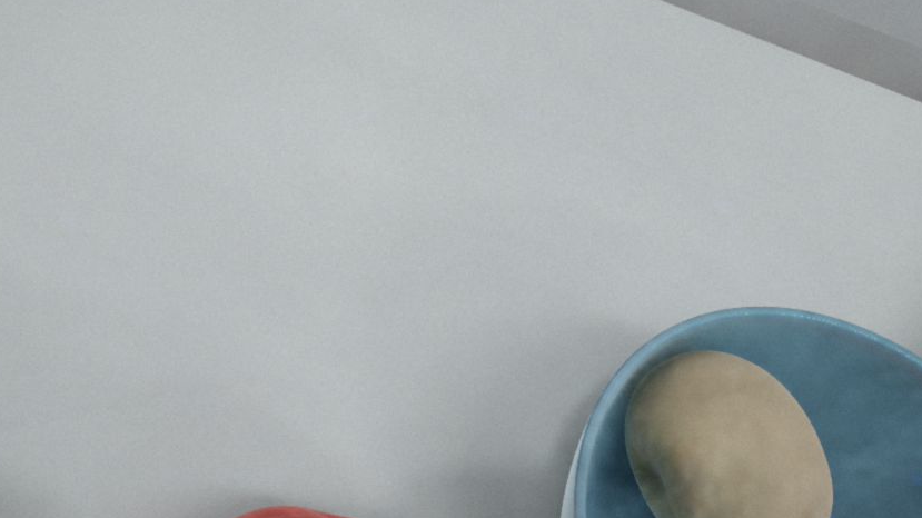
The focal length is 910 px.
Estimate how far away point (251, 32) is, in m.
0.414
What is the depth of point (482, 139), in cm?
40.3
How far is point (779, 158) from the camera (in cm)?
43.0
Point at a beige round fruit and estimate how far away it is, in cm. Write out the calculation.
Location: (760, 489)
Edge pixels: (647, 504), (810, 422)
Apparent size = √((810 - 647)² + (504 - 422)²) = 182 px
True size ≈ 5.2 cm
Depth = focal length · true size / apparent size = 910 · 5.2 / 182 = 26.0 cm
